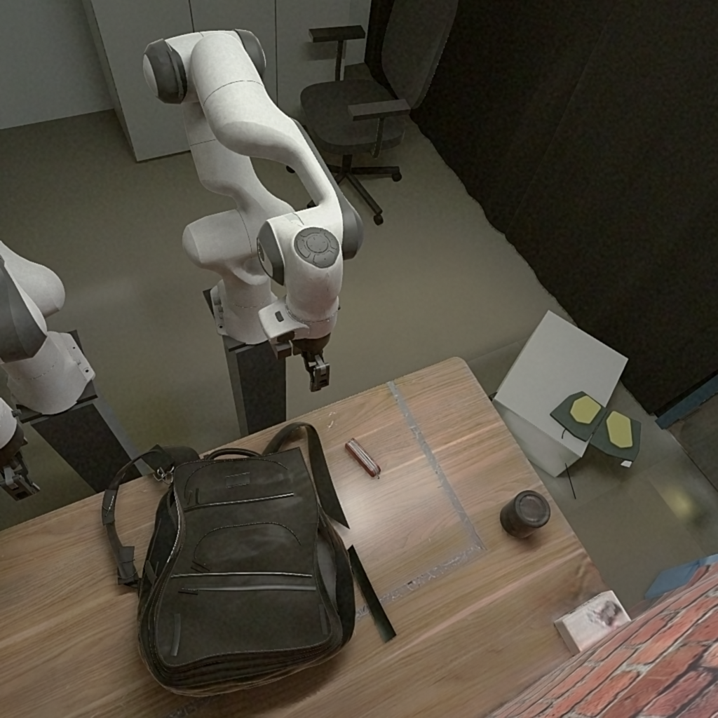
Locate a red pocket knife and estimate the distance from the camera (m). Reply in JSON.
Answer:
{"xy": [358, 456], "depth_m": 1.298}

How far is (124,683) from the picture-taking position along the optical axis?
41.01 inches

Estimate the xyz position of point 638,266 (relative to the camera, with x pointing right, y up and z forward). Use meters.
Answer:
(1.141, 0.379, 2.244)

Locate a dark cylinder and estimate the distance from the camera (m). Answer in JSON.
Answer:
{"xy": [522, 507], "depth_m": 1.201}

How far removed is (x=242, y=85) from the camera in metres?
0.875

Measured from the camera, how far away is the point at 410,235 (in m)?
2.919

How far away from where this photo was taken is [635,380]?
247.2cm

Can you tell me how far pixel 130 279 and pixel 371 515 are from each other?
1.867 meters

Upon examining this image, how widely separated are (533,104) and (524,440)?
4.851 feet

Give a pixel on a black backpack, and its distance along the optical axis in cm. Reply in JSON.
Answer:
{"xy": [253, 559], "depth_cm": 105.6}

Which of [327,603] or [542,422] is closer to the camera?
[327,603]

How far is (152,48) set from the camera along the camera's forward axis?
938 mm

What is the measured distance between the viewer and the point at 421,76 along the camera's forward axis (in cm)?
238.8

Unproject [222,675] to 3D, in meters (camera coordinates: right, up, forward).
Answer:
(-0.231, -0.537, 0.932)

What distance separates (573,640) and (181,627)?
2.537ft

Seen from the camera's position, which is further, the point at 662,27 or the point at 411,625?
the point at 662,27

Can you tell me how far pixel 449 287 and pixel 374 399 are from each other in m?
1.490

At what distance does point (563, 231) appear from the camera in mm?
2563

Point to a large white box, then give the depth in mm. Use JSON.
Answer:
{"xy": [573, 379], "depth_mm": 2264}

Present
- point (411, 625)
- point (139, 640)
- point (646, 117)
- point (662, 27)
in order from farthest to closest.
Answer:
point (646, 117)
point (662, 27)
point (411, 625)
point (139, 640)

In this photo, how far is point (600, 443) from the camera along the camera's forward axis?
2106mm
